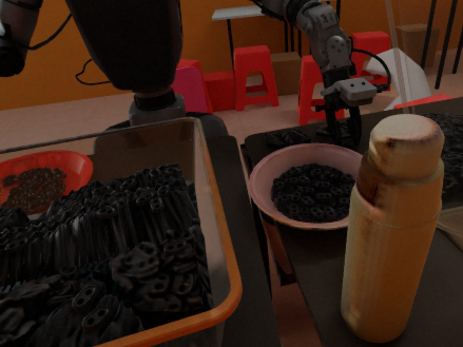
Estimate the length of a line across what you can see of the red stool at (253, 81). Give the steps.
Real size ≈ 43.4 cm
Edges: (249, 46), (257, 103)
Apparent size = sqrt((257 - 249)^2 + (103 - 46)^2) = 58 px
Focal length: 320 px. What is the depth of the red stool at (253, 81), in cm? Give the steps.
Distance = focal length * real size / apparent size = 320 * 43.4 / 58 = 239.4 cm
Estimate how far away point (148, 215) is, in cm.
36.2
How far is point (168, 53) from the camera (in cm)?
66.1
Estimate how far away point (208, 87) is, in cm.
242.0
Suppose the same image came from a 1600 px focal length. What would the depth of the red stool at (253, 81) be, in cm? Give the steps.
Distance = focal length * real size / apparent size = 1600 * 43.4 / 58 = 1197.2 cm
